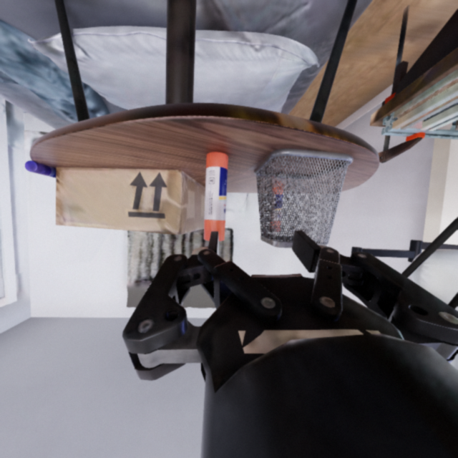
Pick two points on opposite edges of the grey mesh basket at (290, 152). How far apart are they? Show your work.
Actual size ~ 10.1 cm
Opposite edges: (257, 195), (338, 202)
Size in the image = sqrt((338 - 257)**2 + (202 - 195)**2) = 81 px
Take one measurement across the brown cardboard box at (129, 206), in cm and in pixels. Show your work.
Actual size ~ 10.5 cm
Opposite edges: (129, 230), (131, 168)
Size in the image = sqrt((131 - 129)**2 + (230 - 168)**2) = 62 px
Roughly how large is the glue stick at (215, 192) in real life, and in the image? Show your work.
Actual size ~ 7.9 cm
Opposite edges: (215, 220), (217, 151)
Size in the image = sqrt((217 - 215)**2 + (220 - 151)**2) = 69 px
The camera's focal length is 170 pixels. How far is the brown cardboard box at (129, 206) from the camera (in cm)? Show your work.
Depth = focal length * actual size / size in the image = 170 * 10.5 / 62 = 28.8 cm
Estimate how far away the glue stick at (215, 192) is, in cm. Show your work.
Depth = focal length * actual size / size in the image = 170 * 7.9 / 69 = 19.5 cm
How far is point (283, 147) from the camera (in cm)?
17.6
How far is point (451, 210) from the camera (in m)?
0.957
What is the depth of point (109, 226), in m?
0.294
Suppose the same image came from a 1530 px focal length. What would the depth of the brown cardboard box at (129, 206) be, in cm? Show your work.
Depth = focal length * actual size / size in the image = 1530 * 10.5 / 62 = 259.1 cm
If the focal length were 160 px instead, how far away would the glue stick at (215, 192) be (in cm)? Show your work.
Depth = focal length * actual size / size in the image = 160 * 7.9 / 69 = 18.3 cm
